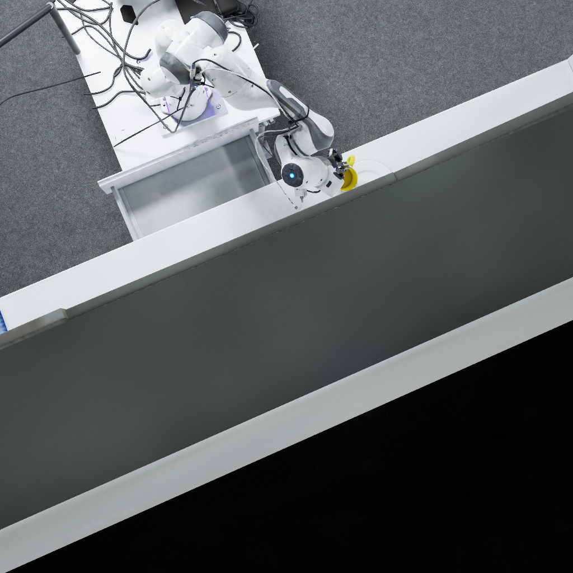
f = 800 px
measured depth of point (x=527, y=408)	3.61 metres
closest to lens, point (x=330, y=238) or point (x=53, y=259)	point (x=330, y=238)
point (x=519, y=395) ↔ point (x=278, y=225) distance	2.58 metres
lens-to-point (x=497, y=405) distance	3.60 metres
